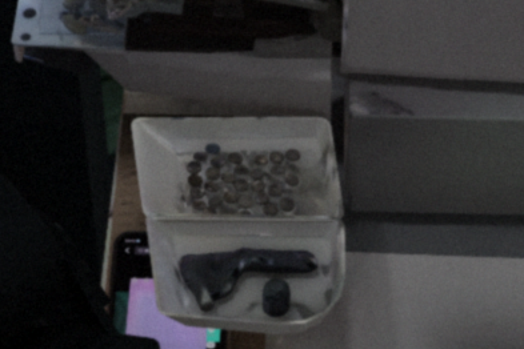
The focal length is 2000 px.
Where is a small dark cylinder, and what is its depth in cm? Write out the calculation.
Location: (271, 301)
Endpoints: (276, 278), (276, 316)
Span in the image = 316 - 278 = 38 px
Actual span ≈ 2.4 cm
Depth = focal length * actual span / span in the image = 2000 * 2.4 / 38 = 126.3 cm
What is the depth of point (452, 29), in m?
1.288
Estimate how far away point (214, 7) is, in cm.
136.2
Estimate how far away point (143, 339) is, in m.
1.076
